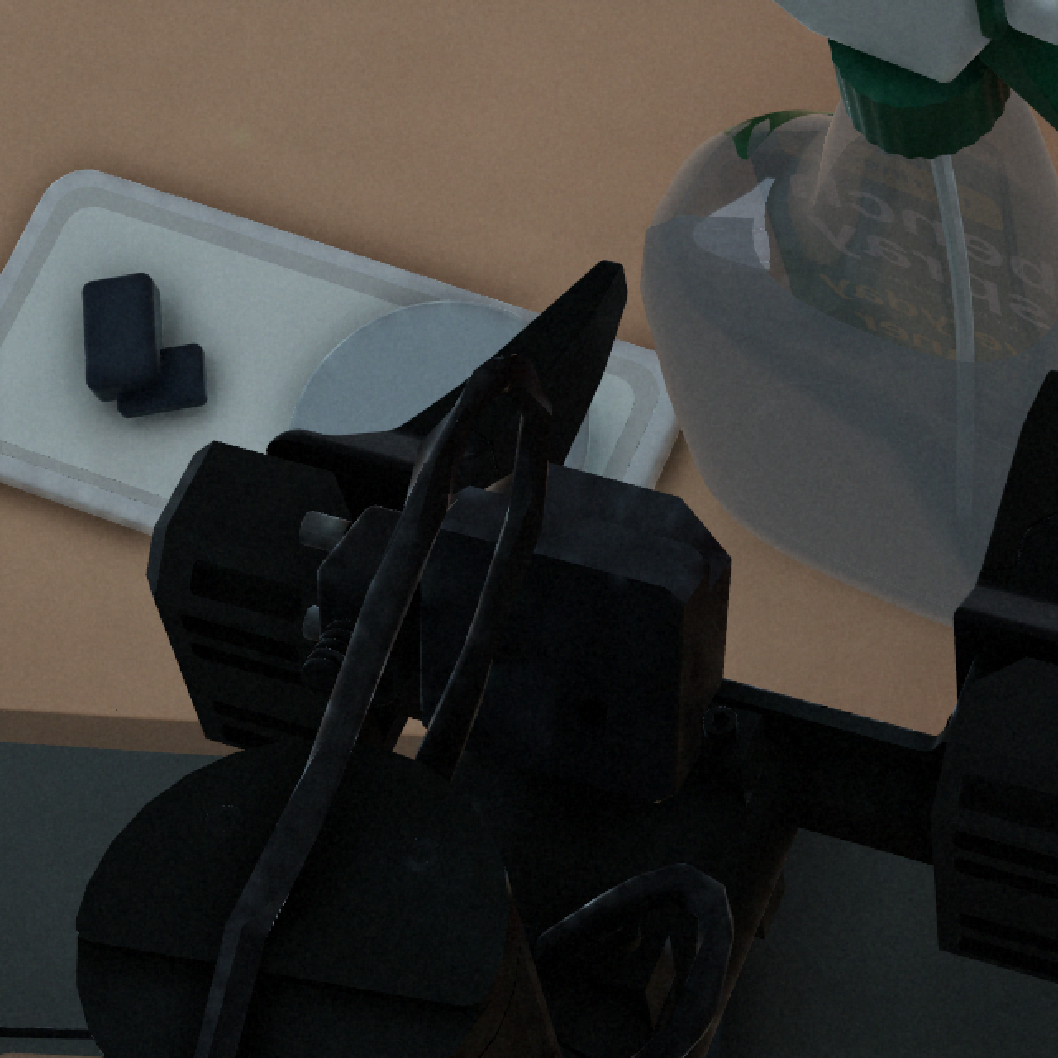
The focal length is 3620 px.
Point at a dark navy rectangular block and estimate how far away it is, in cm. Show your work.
Position in the image: (128, 356)
Endpoints: (129, 274), (153, 414)
Size in pixels = √((153 - 129)² + (414 - 274)²) = 142 px
True size ≈ 3.5 cm
Distance = focal length × true size / size in pixels = 3620 × 3.5 / 142 = 89.2 cm
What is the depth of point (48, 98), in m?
0.937
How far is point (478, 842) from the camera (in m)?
0.472
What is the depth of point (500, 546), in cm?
49.8
